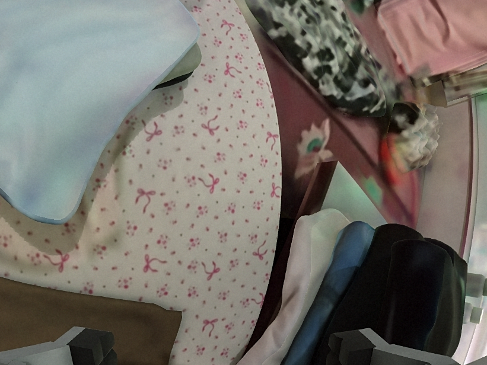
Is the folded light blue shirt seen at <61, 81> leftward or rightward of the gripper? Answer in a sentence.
From the hand's current position, the folded light blue shirt seen at <61, 81> is to the left.
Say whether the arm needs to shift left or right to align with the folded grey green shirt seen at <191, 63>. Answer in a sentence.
In this image, the folded grey green shirt seen at <191, 63> sits on the gripper's left.
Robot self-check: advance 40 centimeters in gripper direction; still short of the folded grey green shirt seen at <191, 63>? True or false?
False.
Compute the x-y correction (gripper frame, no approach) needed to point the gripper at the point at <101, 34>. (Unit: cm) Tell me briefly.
Move 11.6 centimeters left and 21.2 centimeters up.
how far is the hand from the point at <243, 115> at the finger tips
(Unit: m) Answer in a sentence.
Measured at the fingertips, my distance to the point at <243, 115> is 0.363 meters.
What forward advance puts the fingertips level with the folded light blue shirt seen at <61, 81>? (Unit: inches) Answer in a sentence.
The remaining forward travel before the fingers are even with the folded light blue shirt seen at <61, 81> is 4.2 inches.
